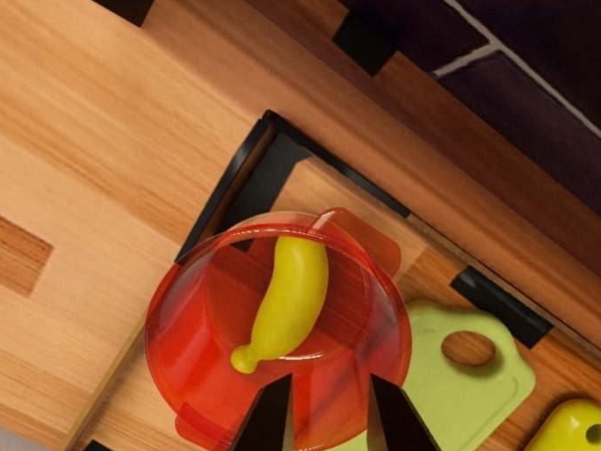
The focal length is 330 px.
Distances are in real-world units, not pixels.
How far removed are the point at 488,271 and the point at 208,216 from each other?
107 millimetres

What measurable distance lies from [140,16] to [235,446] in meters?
0.140

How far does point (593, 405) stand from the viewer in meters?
0.152

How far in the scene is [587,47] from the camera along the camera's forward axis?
0.060 meters

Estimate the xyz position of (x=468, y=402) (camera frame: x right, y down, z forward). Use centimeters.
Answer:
(8.3, 8.6, 15.3)

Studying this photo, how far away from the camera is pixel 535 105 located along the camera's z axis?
9.2 centimetres

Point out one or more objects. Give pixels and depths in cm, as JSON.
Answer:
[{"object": "low brown wall", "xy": [588, 345], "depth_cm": 13.1}, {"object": "yellow banana", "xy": [304, 264], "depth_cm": 12.4}, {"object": "knife", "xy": [562, 436], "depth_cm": 15.3}]

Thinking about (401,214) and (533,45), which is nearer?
(533,45)

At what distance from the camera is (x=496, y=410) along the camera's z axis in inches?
6.06

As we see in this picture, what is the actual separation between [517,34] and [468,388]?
148 millimetres

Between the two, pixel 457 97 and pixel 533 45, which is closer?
pixel 533 45

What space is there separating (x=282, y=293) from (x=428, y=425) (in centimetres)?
10.5

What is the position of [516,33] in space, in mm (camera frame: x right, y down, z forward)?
(49, -42, 71)

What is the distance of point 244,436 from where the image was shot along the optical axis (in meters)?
0.074

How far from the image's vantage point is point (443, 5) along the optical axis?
3.16 inches

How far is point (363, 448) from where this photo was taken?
0.537 ft

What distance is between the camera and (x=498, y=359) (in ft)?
0.500
